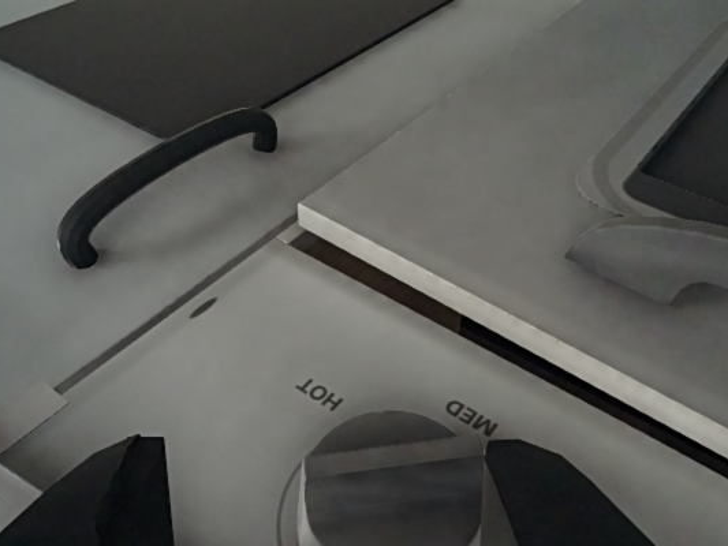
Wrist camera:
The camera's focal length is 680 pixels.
(1) Work out how far point (245, 335) is from point (489, 104). (in centimetres) Round it.
Solution: 13
(2) I'd like the distance from the camera to point (175, 324). (in centimetres) Round it.
Solution: 19
(3) checking depth order, point (245, 335) or point (414, 530) nearer the camera?
Solution: point (414, 530)
